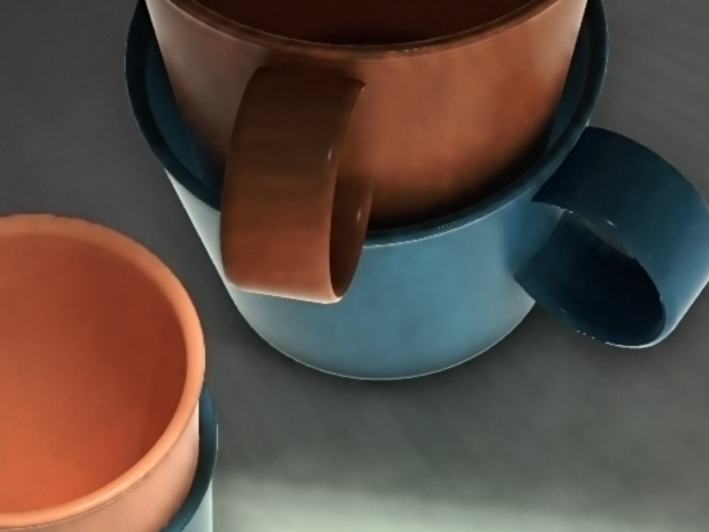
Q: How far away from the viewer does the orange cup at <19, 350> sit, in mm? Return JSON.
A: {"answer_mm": 519}
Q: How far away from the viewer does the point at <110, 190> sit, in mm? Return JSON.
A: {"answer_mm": 592}
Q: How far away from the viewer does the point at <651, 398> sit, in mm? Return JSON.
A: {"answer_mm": 567}
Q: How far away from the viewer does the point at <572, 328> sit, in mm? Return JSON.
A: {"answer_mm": 574}
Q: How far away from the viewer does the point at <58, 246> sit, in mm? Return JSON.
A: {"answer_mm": 505}
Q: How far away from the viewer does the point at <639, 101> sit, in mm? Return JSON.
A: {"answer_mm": 594}
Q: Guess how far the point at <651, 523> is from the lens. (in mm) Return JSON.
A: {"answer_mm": 556}
